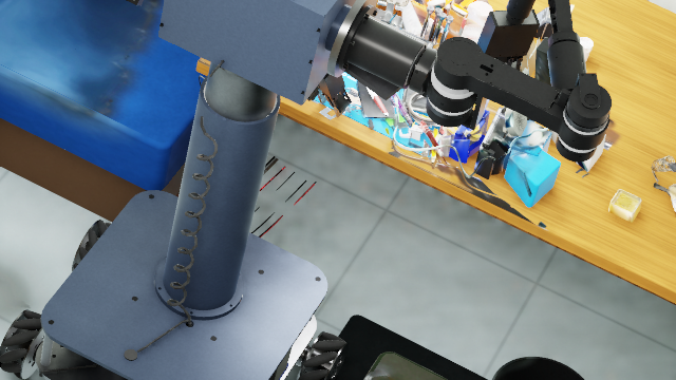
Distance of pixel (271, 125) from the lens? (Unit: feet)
13.6 ft

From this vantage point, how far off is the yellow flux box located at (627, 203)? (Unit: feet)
14.7 ft

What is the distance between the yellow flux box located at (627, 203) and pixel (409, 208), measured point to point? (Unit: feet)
2.8 ft

